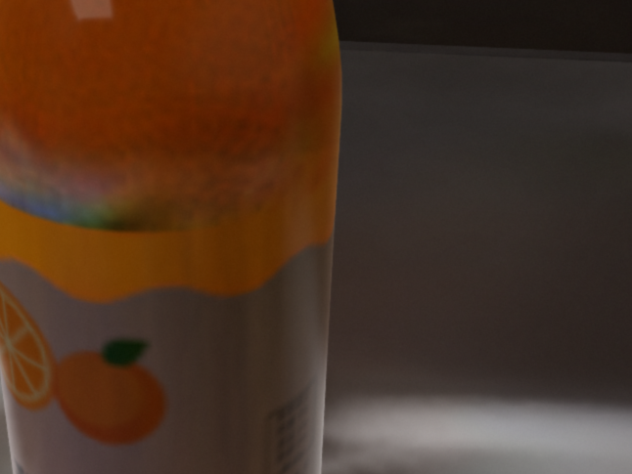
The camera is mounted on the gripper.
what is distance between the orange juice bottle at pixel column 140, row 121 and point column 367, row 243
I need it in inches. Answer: 11 in.
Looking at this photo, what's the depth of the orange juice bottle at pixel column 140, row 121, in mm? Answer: 152 mm.
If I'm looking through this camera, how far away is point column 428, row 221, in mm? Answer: 452 mm.
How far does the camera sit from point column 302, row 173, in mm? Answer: 171 mm.
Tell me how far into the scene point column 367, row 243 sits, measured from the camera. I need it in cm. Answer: 43 cm.
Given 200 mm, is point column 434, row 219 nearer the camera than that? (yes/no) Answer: No.
